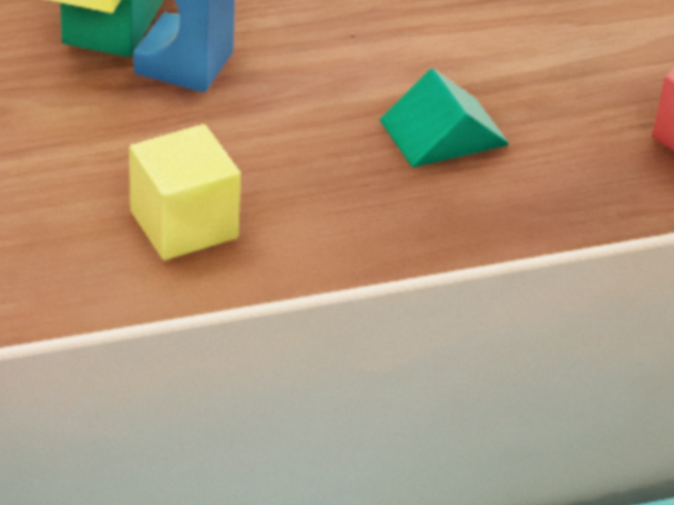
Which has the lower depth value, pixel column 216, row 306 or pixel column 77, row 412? pixel column 77, row 412
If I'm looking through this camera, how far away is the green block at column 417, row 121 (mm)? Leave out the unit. 710
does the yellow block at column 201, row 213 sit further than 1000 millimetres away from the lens No
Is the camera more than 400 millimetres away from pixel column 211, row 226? Yes
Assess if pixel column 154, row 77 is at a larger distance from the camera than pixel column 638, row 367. Yes
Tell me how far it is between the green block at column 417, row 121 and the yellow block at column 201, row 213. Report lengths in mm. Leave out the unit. 99
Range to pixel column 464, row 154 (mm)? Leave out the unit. 710
